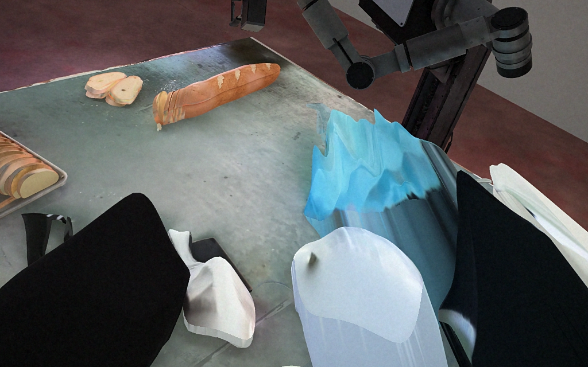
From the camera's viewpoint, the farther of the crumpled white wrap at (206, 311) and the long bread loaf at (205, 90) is the long bread loaf.
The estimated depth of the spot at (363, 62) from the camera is 117.0 centimetres.
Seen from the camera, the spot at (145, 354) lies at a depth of 84.5 centimetres.
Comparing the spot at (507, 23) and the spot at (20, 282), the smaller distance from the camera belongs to the spot at (20, 282).
